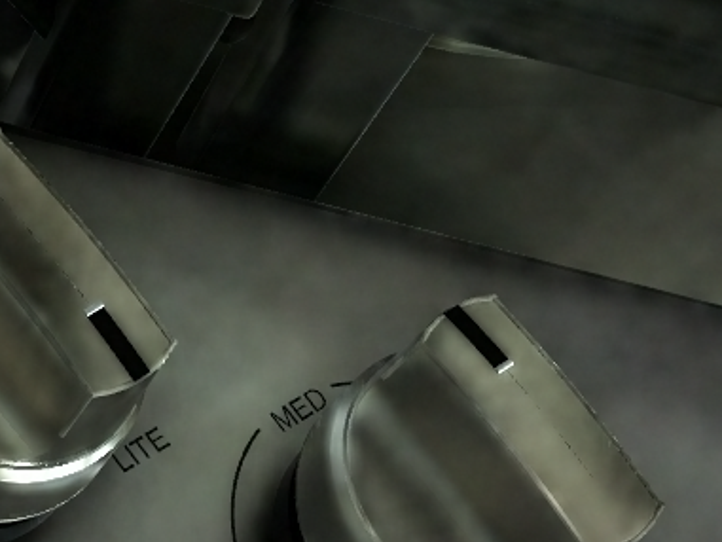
What's the distance to the stove knob at (421, 523) from the camera position in centimeters?
Answer:
about 49.2 cm
Find the depth of the spot at (364, 393). Use centimeters.
Answer:
about 49.7 cm
In this image, which is closer: the spot at (52, 264) or the spot at (599, 262)?
Answer:
the spot at (52, 264)
How distant is the stove knob at (421, 523) from the spot at (268, 262) in centimeters?
Answer:
about 5.6 cm
